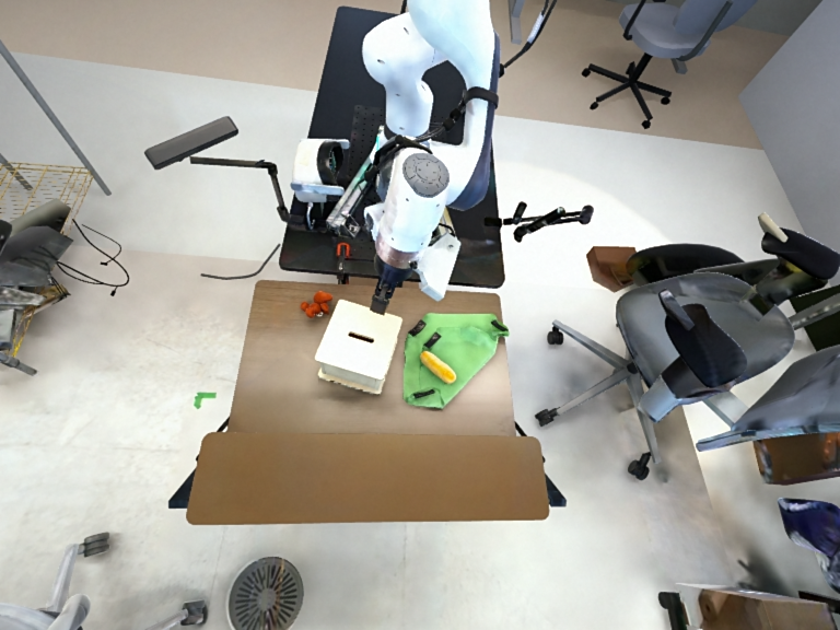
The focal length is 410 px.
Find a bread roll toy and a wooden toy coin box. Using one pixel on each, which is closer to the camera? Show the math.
Bread roll toy: at (443, 369), depth ≈ 95.8 cm
Wooden toy coin box: at (356, 354), depth ≈ 85.9 cm
Depths: 85.9 < 95.8
Closer to the camera: wooden toy coin box
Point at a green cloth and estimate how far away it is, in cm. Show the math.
Location: (466, 336)
Edges: (415, 325), (471, 378)
Apparent size = sqrt((471 - 415)^2 + (378 - 325)^2) = 77 px
Real size ≈ 18.8 cm
Depth = focal length * real size / apparent size = 410 * 18.8 / 77 = 100.1 cm
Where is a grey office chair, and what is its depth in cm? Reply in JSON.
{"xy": [668, 325], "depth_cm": 103.0}
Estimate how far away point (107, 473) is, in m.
1.410
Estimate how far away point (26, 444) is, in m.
1.416
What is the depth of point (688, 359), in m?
0.985
